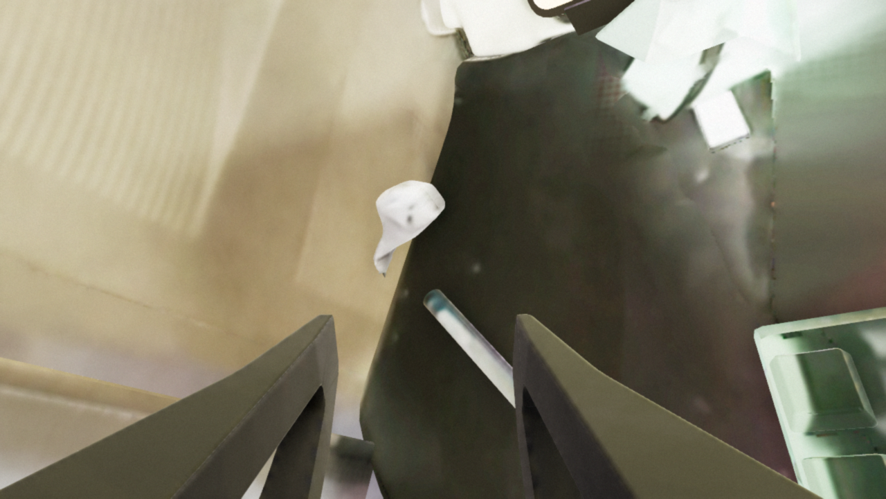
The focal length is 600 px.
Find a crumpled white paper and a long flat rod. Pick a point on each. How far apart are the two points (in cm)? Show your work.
Crumpled white paper: pixel (406, 206), depth ≈ 25.7 cm
Long flat rod: pixel (451, 320), depth ≈ 23.6 cm
Offset in the image plane ≈ 5.0 cm
Depth offset = 25.7 − 23.6 = 2.1 cm
Distance = √(offset in the image plane² + depth offset²) = √(5.0² + 2.1²) = 5.4 cm
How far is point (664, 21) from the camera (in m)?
0.241
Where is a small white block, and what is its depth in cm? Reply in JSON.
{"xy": [713, 113], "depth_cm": 21.6}
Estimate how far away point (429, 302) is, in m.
0.246
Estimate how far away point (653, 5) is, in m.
0.245
